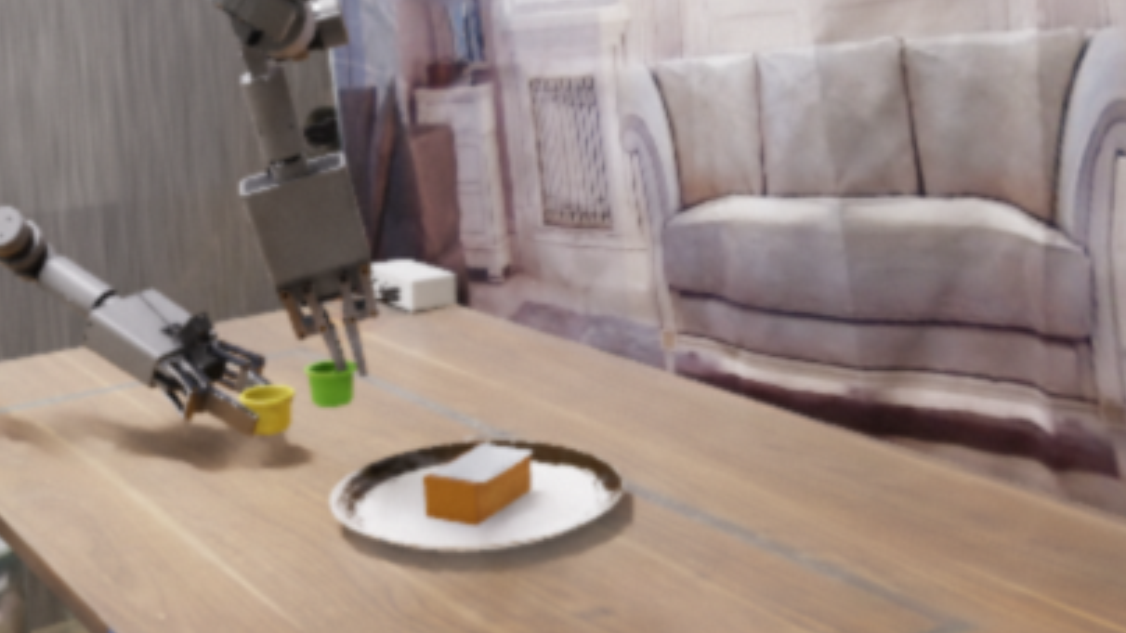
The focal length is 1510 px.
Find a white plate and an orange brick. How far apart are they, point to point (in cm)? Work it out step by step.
White plate: at (399, 489), depth: about 139.5 cm
Orange brick: at (477, 500), depth: about 129.7 cm
Difference in the image plane: about 7.9 cm
Depth difference = 139.5 - 129.7 = 9.8 cm
Straight-line distance = sqrt(difference in the image plane^2 + depth difference^2) = sqrt(7.9^2 + 9.8^2) = 12.6 cm
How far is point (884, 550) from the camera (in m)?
1.226
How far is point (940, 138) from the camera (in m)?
1.401
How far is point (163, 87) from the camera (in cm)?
318.6
